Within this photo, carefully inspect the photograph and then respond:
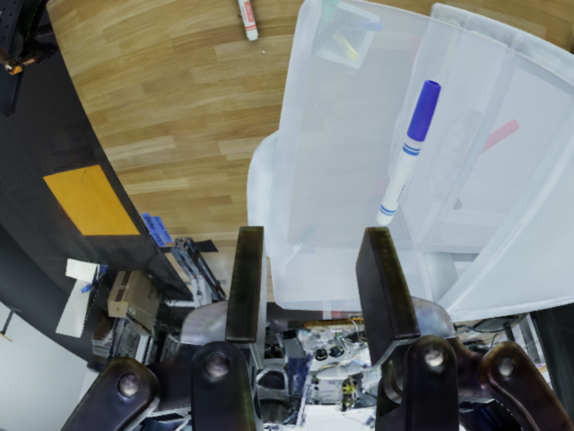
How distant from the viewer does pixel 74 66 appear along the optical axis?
348 millimetres

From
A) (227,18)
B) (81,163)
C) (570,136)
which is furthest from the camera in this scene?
(81,163)

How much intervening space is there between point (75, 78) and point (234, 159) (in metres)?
0.335

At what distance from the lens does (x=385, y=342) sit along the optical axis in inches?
2.48

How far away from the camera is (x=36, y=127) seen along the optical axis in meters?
1.200

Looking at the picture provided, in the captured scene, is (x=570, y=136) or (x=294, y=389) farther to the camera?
(x=294, y=389)

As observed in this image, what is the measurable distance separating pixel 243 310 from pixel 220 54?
0.398 metres

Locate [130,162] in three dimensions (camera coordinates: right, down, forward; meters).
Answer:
(-0.307, -0.103, 0.497)

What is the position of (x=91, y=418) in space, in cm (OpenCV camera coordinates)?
(-4.0, 4.1, 3.8)

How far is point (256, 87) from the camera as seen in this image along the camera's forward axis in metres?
0.397

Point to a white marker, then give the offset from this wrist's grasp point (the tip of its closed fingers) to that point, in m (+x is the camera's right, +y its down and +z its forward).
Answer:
(248,20), offset (-0.059, -0.264, 0.220)

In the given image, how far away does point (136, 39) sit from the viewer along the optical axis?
33.1cm

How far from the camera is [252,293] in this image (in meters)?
0.067

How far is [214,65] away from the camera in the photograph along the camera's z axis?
370 millimetres

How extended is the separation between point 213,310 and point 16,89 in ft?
2.181

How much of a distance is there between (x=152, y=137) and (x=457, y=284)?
501 mm

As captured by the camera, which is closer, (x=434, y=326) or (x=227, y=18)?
(x=434, y=326)

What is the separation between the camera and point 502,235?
0.554 ft
